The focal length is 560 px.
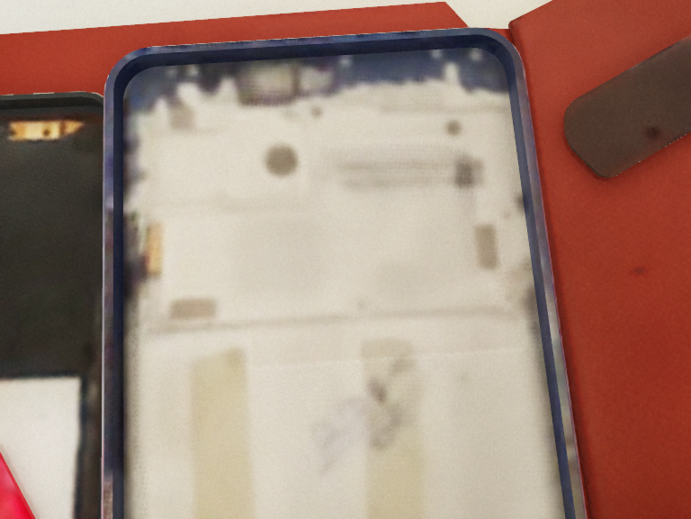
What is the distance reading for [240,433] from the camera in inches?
3.70

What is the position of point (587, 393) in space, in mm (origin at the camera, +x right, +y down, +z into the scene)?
(52, 28, 120)

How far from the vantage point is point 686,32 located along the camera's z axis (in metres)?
0.14

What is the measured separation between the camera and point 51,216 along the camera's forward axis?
12.2cm

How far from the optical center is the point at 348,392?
95 mm

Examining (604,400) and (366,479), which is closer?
(366,479)

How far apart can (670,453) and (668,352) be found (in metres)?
0.02

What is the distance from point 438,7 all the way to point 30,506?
14.0cm

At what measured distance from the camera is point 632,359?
0.12 metres

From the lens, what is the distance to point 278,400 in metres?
0.10

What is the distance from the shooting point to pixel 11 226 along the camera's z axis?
121 millimetres

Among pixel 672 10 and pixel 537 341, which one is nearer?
pixel 537 341

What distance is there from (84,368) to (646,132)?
13.3 centimetres

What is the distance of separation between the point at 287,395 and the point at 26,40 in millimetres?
105

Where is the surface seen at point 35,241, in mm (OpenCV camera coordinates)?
(-67, -4, 121)

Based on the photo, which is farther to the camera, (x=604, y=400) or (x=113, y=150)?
(x=604, y=400)

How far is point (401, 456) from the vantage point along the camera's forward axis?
0.09m
